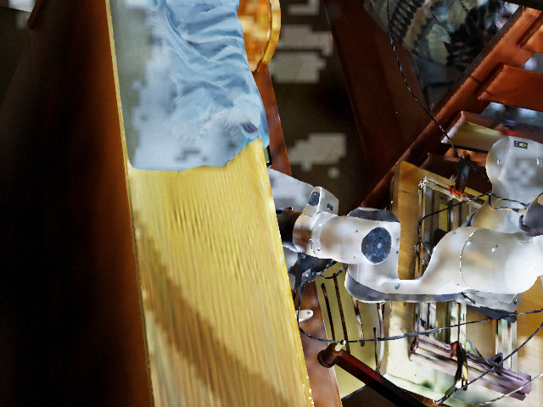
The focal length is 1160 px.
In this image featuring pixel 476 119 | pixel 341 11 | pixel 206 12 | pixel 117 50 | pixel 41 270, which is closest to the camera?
pixel 117 50

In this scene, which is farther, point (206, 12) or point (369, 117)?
point (369, 117)

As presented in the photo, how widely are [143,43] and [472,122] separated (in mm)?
1621

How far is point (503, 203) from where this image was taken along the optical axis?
2308 mm

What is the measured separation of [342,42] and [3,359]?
2039mm

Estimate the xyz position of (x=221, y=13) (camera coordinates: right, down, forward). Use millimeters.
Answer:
(-89, -341, 2087)

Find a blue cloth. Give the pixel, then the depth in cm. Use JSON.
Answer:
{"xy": [175, 92], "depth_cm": 185.3}

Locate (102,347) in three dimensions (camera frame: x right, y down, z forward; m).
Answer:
(-0.261, 0.221, 1.788)

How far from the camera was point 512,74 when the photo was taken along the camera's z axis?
10.372 ft

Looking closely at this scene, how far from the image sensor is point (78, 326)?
1.913 meters

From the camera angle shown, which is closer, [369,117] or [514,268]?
[514,268]

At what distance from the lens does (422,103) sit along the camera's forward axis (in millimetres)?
3448

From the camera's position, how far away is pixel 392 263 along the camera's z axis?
2.219m

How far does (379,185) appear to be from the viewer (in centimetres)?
352.6

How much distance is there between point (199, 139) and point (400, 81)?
1.822 metres

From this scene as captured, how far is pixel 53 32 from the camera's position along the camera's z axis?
7.583 ft

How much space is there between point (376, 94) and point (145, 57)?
2003 millimetres

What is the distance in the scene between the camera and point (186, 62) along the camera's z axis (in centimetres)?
193.5
